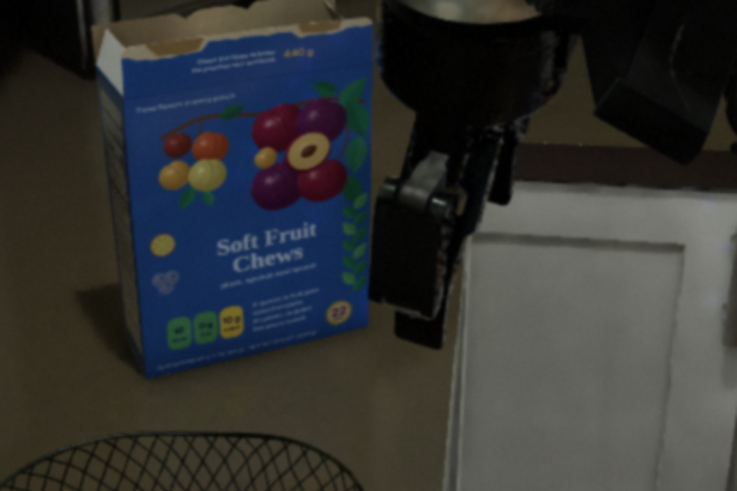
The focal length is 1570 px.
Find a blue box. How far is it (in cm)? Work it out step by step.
Location: (195, 142)
Endpoints: (228, 5), (268, 350)
Apparent size = √((268 - 228)² + (350 - 5)²) = 347 px
Real size ≈ 24.7 cm
Distance = focal length · real size / apparent size = 1570 · 24.7 / 347 = 111.8 cm
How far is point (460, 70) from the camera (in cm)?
57.3
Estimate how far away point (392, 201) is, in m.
0.585
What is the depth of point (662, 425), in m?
1.567
